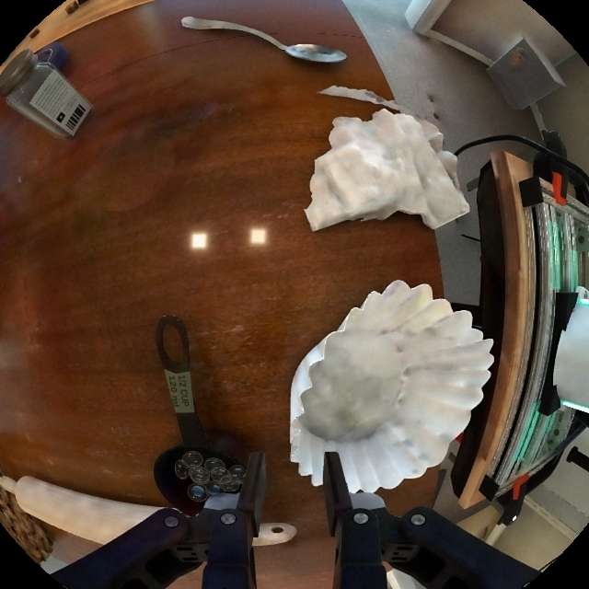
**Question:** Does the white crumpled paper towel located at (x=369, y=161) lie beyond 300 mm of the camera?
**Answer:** Nope

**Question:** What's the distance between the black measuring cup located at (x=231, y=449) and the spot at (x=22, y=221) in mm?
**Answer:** Roughly 301 mm in a straight line.

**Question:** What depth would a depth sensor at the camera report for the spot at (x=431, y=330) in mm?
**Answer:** It's about 171 mm away.

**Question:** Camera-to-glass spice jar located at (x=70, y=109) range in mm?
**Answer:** It's about 124 mm away.

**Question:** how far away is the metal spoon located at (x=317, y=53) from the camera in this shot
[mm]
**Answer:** Close to 171 mm.

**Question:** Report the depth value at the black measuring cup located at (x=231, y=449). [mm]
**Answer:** 153 mm, roughly.

